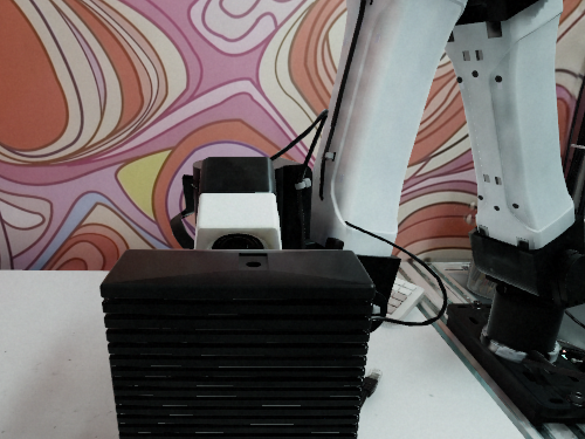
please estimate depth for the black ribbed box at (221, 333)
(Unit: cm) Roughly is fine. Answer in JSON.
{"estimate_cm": 11}
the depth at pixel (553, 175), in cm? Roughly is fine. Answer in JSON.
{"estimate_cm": 40}
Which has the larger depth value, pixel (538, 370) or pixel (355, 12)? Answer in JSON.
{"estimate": "pixel (538, 370)"}
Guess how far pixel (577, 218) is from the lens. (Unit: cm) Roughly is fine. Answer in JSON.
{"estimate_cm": 43}
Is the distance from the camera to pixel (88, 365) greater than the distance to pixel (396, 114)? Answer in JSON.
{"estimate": true}
